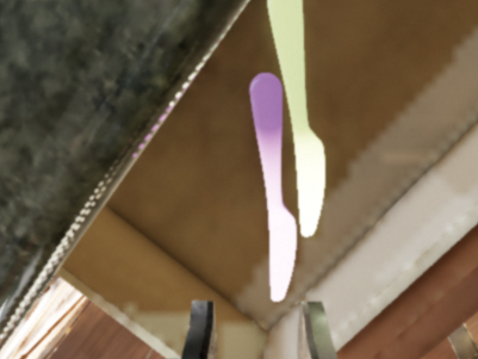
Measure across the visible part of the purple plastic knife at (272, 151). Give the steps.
Physical span ≈ 16.5 cm
Edges: (264, 72), (286, 290)
Apparent span = √((286 - 264)² + (290 - 72)²) = 219 px
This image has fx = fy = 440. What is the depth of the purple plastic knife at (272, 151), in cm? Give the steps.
Distance from the camera = focal length × physical span / apparent span = 440 × 16.5 / 219 = 33.2 cm
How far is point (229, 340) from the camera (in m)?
0.320
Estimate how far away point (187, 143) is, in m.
0.326
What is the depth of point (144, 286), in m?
0.304
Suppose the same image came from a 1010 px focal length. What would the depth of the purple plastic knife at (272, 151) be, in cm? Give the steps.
Distance from the camera = focal length × physical span / apparent span = 1010 × 16.5 / 219 = 76.1 cm
